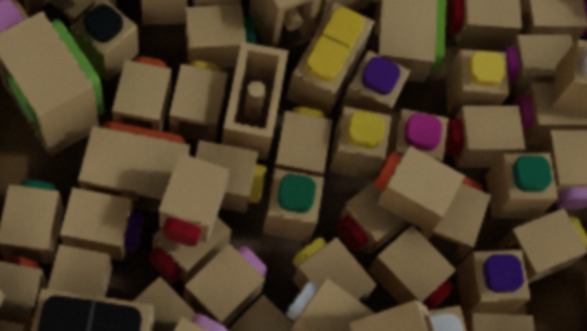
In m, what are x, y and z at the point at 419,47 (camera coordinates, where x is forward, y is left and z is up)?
(0.170, -0.021, 0.020)

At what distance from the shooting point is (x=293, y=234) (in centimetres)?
16.0

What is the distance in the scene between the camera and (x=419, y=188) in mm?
151

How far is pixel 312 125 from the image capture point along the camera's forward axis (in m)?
0.162

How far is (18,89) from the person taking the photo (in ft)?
0.508

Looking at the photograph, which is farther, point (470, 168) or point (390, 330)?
point (470, 168)

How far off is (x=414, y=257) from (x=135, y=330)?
0.046 meters

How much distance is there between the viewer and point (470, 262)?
15.6 cm

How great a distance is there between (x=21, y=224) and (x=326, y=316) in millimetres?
48

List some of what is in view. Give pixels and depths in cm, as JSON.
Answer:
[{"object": "tan brick", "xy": [421, 193], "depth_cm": 15.1}]

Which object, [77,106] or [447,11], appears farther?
[447,11]

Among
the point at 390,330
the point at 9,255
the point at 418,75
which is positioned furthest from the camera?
the point at 418,75

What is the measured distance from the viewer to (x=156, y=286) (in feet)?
0.491

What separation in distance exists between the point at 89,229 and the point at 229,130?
0.027 metres

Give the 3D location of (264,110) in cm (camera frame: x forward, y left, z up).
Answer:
(16.8, 0.5, 0.9)

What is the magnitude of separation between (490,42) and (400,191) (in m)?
0.043

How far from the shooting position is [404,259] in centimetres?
15.5

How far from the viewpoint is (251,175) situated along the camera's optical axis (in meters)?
0.157
